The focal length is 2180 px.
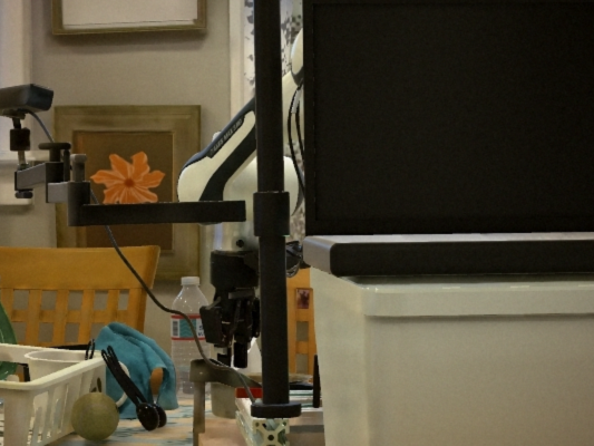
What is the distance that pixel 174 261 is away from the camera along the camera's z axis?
4.661m

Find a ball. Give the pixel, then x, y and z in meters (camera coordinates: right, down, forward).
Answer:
[97, 410], at (-0.273, 0.257, 2.984)

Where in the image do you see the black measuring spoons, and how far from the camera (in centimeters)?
[148, 419], 310.7 centimeters

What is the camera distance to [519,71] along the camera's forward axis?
2175 mm

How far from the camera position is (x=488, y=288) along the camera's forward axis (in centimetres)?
170.6

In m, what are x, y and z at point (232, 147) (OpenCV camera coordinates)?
(-0.089, -0.103, 2.992)

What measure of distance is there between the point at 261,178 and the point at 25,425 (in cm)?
74.6

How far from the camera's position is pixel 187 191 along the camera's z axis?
3060 mm

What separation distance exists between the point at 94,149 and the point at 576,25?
260.2cm

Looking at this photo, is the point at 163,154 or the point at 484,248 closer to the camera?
the point at 484,248

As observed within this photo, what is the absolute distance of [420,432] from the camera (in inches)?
67.91

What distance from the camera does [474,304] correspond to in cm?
170.3

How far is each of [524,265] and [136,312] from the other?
2429 mm

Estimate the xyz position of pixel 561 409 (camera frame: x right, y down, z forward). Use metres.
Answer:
(0.210, 0.148, 1.730)

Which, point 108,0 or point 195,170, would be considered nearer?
point 195,170

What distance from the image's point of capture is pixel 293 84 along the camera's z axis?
292.7 centimetres

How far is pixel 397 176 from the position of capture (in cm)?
216.7

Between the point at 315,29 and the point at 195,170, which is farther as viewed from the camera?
the point at 195,170

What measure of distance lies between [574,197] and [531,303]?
0.493 m
